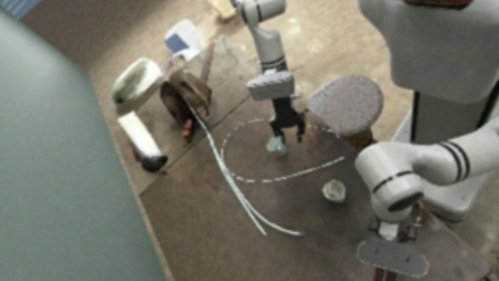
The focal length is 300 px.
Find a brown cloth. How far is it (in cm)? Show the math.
Position in the image: (177, 109)
Opposite edges: (167, 109), (206, 84)
Apparent size = √((206 − 167)² + (109 − 84)²) = 46 px
Real size ≈ 18.0 cm
Distance from the camera = focal length × real size / apparent size = 300 × 18.0 / 46 = 117.4 cm
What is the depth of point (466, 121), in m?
0.964
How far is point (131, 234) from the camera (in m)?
1.899
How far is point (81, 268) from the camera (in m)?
1.352
